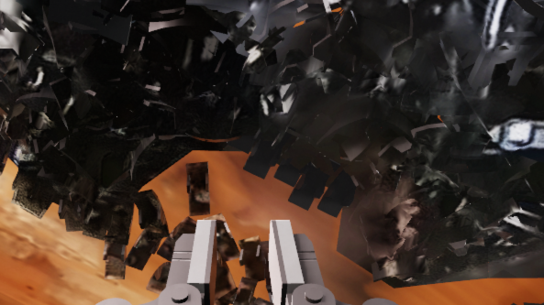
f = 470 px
- the camera and the small dark strip at 203,197 less than 50 centimetres apart? (yes/no)
- yes
- the camera and pixel 419,146 less than 50 centimetres apart? (yes/no)
- yes
- the camera and pixel 388,213 less than 60 centimetres apart? (yes/no)
- yes
- the camera and pixel 479,170 less than 14 centimetres apart? (yes/no)
- no
- the camera and pixel 532,273 less than 60 centimetres apart? (yes/no)
- yes
- the camera and pixel 423,168 less than 10 centimetres apart? (yes/no)
- no
